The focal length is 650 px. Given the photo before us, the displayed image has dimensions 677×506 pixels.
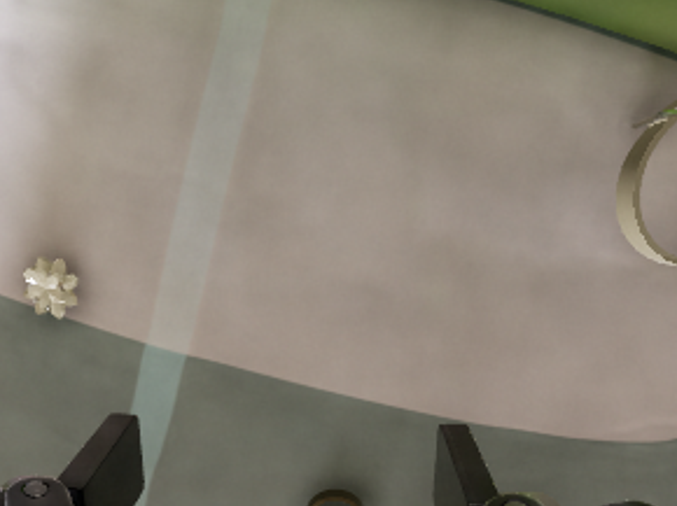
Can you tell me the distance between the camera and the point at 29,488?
0.102 metres

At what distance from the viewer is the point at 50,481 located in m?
0.106

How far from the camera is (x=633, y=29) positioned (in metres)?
0.174

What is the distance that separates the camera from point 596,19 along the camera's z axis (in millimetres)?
178

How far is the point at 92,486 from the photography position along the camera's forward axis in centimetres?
11.7
